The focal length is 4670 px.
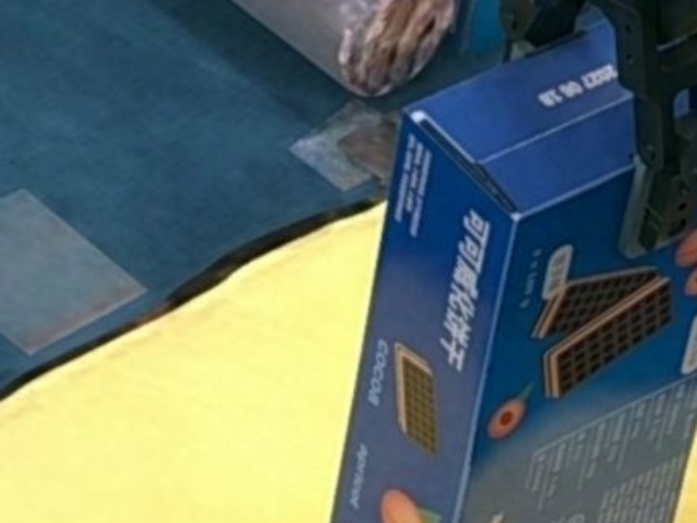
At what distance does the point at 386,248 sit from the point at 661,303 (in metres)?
0.084

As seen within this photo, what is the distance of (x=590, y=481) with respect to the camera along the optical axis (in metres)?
1.393

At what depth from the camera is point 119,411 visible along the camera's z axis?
4.998 feet

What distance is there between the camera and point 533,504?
1.379 metres

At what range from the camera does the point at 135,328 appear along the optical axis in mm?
1552

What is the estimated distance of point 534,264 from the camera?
4.236ft

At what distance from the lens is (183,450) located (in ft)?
4.964

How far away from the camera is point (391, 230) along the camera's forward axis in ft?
4.348

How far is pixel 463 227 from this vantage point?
129.4 centimetres

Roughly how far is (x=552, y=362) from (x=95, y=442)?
23.0 cm

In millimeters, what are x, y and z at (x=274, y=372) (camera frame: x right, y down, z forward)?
(-24, 37, 1544)

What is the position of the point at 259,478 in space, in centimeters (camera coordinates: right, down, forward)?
(-2.9, 7.0, 150.7)
